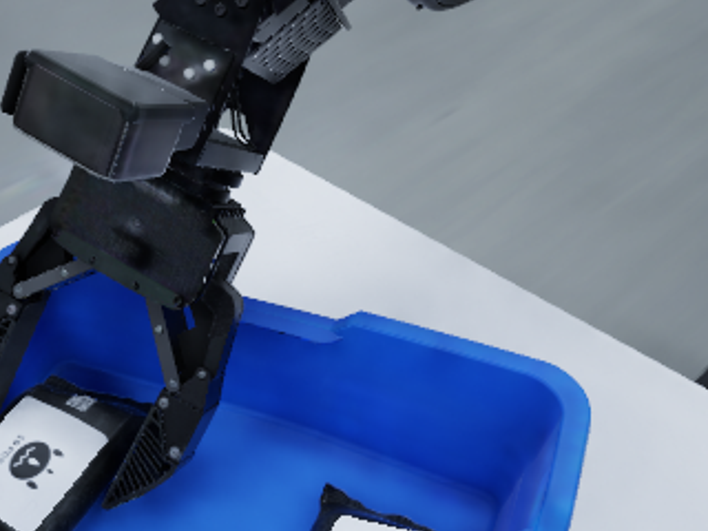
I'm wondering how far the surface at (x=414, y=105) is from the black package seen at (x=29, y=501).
1.85 meters.
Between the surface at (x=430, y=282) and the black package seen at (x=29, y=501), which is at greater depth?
The surface at (x=430, y=282).
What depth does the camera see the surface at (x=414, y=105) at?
2.16 meters.
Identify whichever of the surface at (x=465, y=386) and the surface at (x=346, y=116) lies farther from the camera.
The surface at (x=346, y=116).
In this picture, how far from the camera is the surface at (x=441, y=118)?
2.11 meters.
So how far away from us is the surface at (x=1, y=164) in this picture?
2.00 meters.
